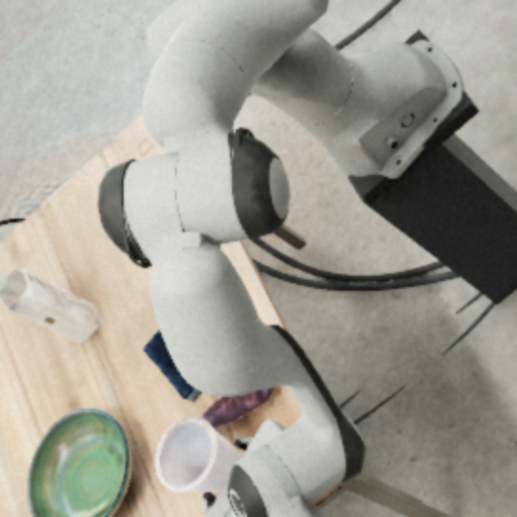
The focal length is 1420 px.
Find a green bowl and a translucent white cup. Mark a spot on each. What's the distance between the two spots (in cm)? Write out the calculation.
Green bowl: pixel (71, 502), depth ≈ 219.0 cm
Translucent white cup: pixel (208, 455), depth ≈ 203.7 cm
Gap in the image plane ≈ 23.9 cm
Depth gap = 219.0 − 203.7 = 15.3 cm
Total distance = √(gap in the image plane² + depth gap²) = √(23.9² + 15.3²) = 28.4 cm
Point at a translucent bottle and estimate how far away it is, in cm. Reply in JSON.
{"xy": [37, 291], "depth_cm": 216.0}
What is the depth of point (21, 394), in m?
2.332
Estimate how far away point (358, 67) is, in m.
1.954
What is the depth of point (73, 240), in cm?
237.0
